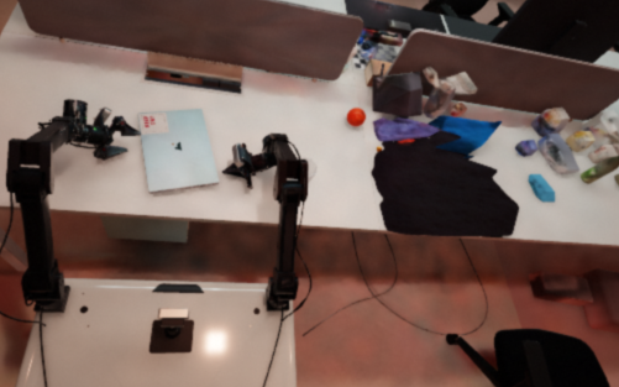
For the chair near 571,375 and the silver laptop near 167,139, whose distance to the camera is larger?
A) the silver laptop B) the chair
B)

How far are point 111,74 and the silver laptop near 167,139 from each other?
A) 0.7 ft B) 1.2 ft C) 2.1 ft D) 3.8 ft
B)

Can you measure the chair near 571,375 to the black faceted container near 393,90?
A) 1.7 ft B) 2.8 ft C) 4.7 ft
C)

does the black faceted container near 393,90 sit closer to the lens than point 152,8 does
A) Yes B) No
B)

